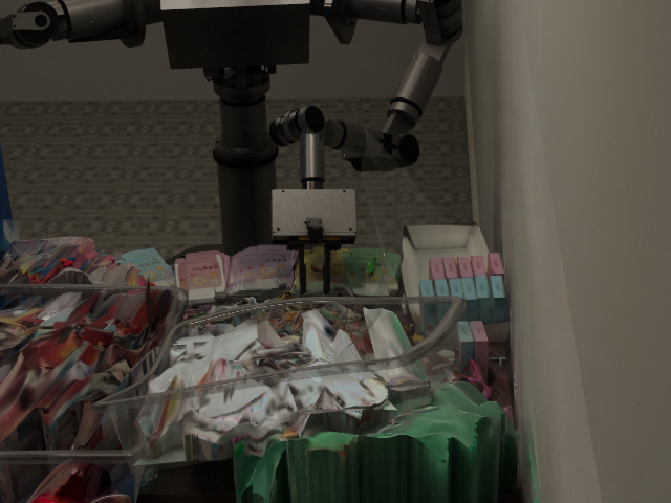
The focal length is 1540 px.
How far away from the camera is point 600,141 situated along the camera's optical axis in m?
1.23

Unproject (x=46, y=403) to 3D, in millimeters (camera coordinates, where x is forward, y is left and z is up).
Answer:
(2232, 420, -222)

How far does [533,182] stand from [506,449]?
1.393ft

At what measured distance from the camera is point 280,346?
90.72 inches

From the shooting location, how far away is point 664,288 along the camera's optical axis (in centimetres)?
90.4

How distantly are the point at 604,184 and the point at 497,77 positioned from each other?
1781 millimetres

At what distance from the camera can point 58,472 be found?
7.047ft

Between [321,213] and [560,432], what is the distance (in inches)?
40.99

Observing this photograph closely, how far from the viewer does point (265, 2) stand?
2.96 metres

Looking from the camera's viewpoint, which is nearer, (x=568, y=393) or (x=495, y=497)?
(x=568, y=393)

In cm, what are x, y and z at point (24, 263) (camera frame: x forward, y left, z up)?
(264.1, 53.4, -2.1)

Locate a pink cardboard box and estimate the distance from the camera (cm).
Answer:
[203,280], 269.5 cm

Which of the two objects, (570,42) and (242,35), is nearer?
(570,42)

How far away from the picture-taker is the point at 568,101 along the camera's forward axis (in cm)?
149.5

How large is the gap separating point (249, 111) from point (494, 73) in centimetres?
55.3

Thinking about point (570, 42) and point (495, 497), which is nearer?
point (570, 42)

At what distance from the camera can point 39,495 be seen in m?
2.11

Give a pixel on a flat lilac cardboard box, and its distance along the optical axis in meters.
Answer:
(265,271), 2.706 meters

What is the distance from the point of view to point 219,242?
4.49 meters
